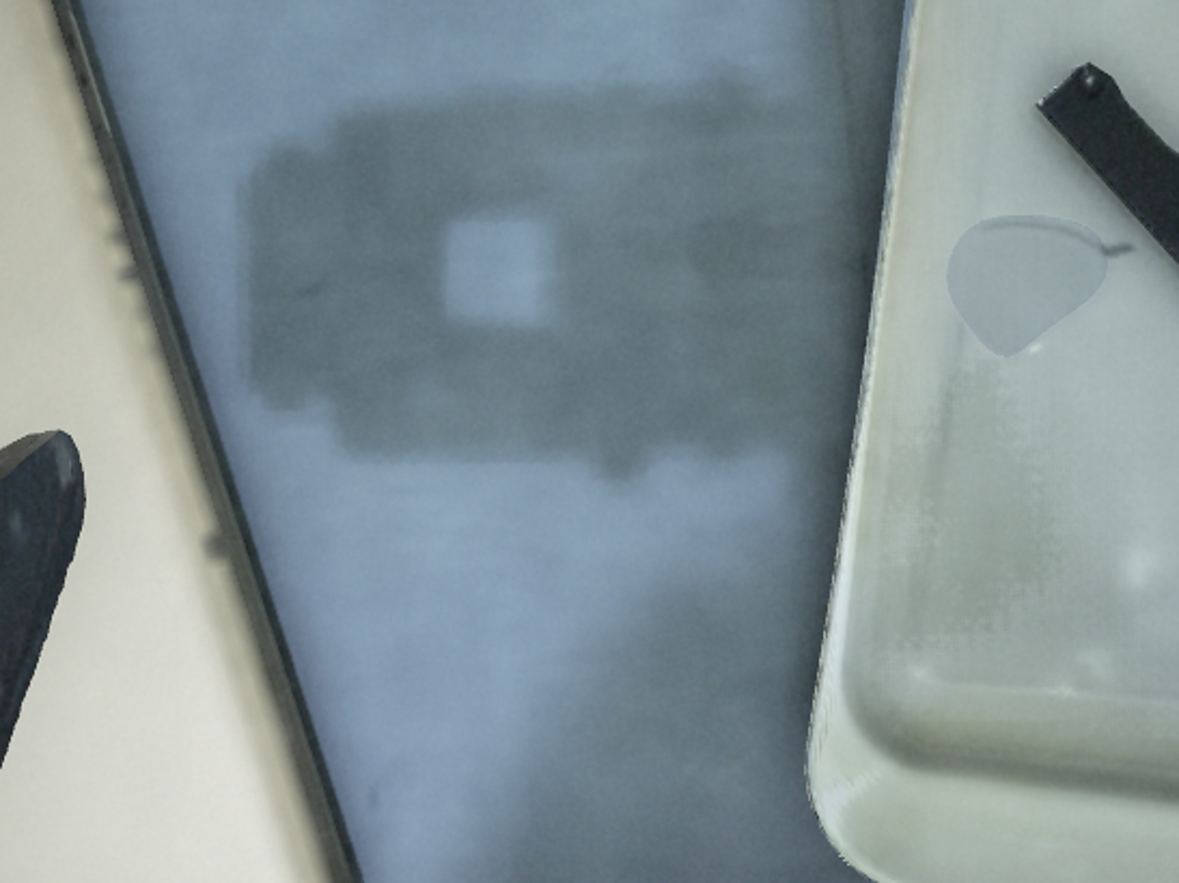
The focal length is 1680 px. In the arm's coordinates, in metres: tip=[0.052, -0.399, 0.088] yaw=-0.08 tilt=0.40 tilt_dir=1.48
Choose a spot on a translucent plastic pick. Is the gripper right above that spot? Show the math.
Translucent plastic pick: pixel (1016, 272)
Going straight down, the gripper lands at: (676, 357)
Gap right in the image ≈ 0.039 m
Gap up in the image ≈ 0.006 m
Image right, in the arm's axes = (cos(yaw), sin(yaw)) = (cos(-0.08), sin(-0.08)) = (0.997, -0.080)
Image up, in the arm's axes = (-sin(yaw), cos(yaw)) = (0.080, 0.997)
Move = gap right * image right + gap up * image up = 0.039 * (0.997, -0.080) + 0.006 * (0.080, 0.997) = (0.039, 0.003) m
Goal = tip + move = (0.052, -0.399) + (0.039, 0.003) = (0.091, -0.396) m
Distance to move = sqrt(0.039^2 + 0.003^2) = 0.039 m
Lined up (within 0.02 m)? 0.039 >= 0.02, so no
